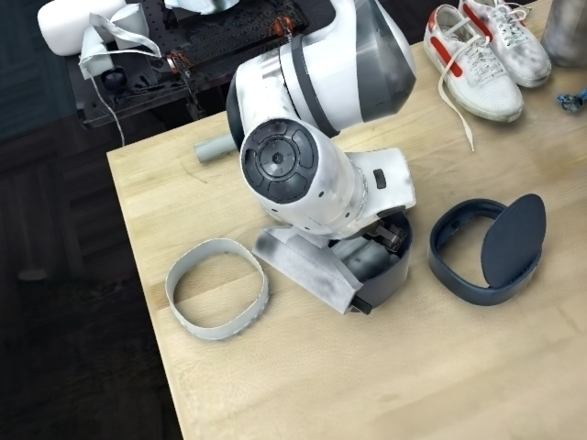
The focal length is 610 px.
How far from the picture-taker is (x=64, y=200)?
2086mm

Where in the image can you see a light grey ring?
[188,260]

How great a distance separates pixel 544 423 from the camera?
0.720m

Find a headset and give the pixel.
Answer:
(93, 33)

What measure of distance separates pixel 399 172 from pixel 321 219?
0.118 m

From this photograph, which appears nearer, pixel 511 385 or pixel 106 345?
pixel 511 385

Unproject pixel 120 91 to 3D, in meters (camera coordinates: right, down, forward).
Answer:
(-0.322, -0.240, 1.135)

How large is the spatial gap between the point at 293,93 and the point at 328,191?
3.93 inches

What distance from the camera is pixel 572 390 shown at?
73.7 centimetres

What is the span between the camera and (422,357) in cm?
77.9

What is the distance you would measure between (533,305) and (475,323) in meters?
0.080

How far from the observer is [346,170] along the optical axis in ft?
1.814

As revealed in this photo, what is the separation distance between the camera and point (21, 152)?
7.309 ft

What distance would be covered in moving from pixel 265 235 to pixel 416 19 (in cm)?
193.9

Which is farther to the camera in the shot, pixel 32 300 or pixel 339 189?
pixel 32 300

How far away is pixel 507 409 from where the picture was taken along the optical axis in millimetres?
733

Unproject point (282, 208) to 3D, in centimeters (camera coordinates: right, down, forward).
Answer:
(-0.9, -1.0, 52.5)

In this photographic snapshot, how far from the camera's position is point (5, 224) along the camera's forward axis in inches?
81.03

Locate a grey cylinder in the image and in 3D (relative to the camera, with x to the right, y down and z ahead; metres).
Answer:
(214, 148), at (-0.127, -0.114, 0.974)

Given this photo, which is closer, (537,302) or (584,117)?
(537,302)
